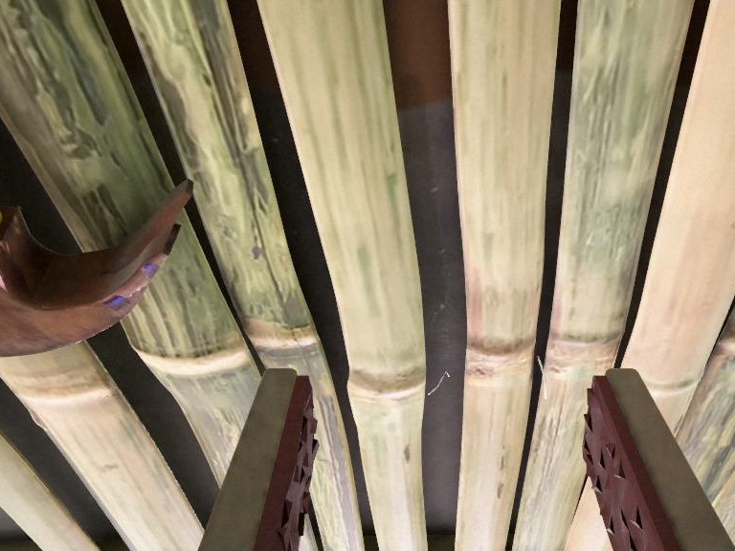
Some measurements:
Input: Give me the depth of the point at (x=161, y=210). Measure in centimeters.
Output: 18.9 centimetres.
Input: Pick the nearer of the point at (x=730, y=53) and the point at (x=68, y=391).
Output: The point at (x=730, y=53).
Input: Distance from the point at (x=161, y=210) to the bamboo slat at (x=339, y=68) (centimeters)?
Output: 6.1 centimetres.
